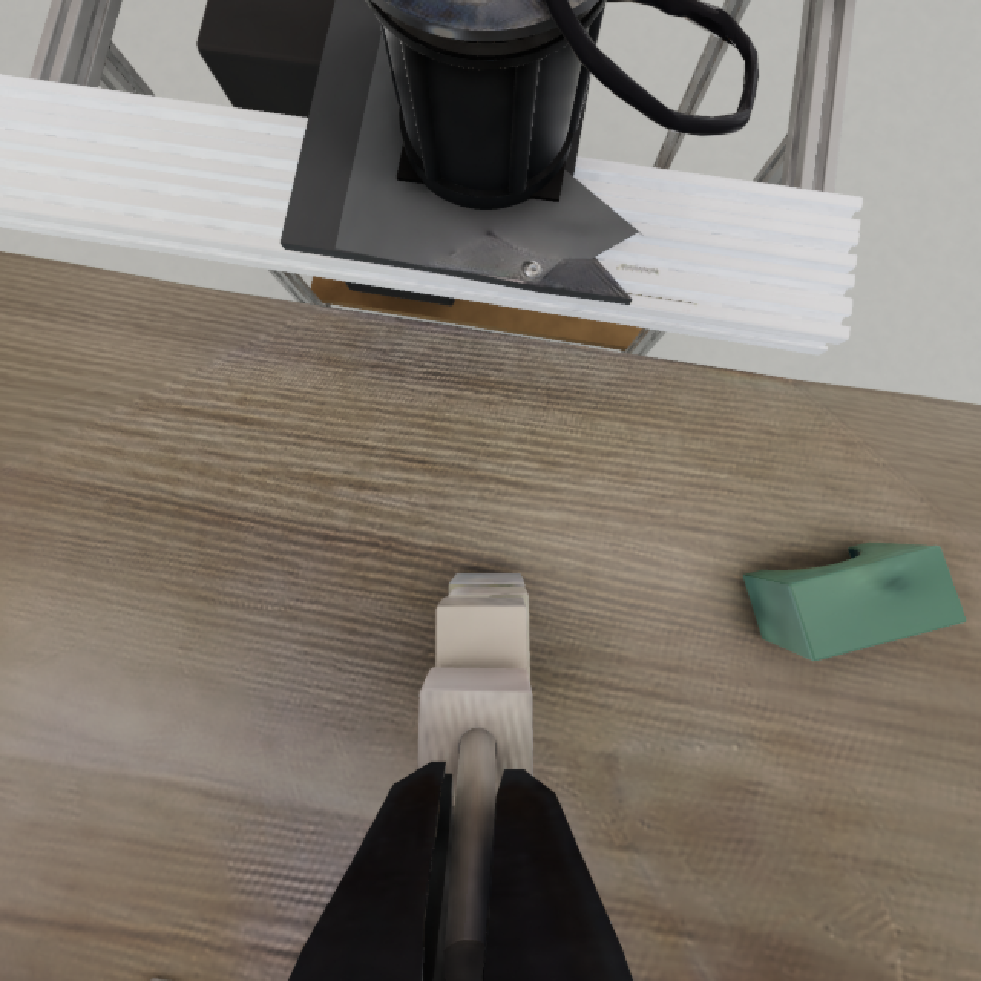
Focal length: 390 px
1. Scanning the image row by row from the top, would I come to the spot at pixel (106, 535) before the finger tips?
Yes
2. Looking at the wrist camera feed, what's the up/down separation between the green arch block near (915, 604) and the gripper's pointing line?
Up by 0.019 metres
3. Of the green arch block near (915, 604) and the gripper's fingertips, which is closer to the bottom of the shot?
The gripper's fingertips
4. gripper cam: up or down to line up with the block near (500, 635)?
Up
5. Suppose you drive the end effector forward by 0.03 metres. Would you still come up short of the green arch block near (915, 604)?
Yes
